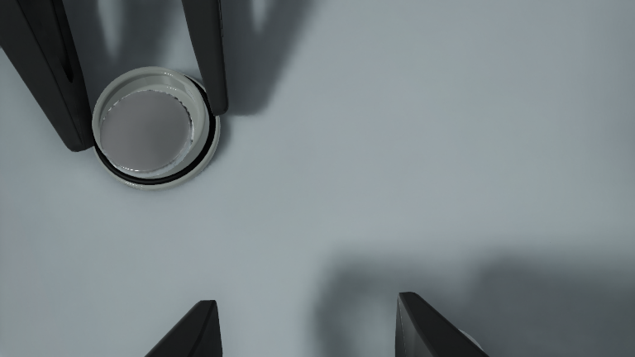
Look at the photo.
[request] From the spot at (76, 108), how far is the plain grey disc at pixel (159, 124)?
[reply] approx. 1.8 cm
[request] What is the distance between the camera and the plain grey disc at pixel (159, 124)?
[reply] approx. 14.7 cm
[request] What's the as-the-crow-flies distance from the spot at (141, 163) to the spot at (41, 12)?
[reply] approx. 4.4 cm
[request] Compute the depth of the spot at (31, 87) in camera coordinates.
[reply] approx. 13.6 cm
